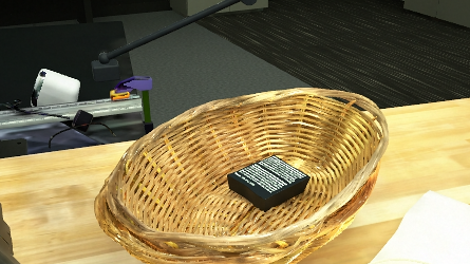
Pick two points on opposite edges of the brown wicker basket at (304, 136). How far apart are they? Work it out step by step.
Real size ≈ 17.7 cm
Edge pixels: (106, 193), (380, 159)
Size in the image = √((380 − 106)² + (193 − 159)²) = 276 px
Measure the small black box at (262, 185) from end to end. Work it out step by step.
Real size ≈ 4.9 cm
Edge pixels: (241, 195), (299, 170)
Size in the image = √((299 − 241)² + (195 − 170)²) = 63 px
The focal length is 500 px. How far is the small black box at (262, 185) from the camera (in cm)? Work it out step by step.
Distance = focal length × real size ÷ size in the image = 500 × 4.9 ÷ 63 = 38.9 cm
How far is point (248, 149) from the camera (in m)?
0.434
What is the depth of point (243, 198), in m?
0.386
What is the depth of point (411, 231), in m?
0.404
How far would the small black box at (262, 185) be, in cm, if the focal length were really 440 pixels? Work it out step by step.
Distance = focal length × real size ÷ size in the image = 440 × 4.9 ÷ 63 = 34.2 cm
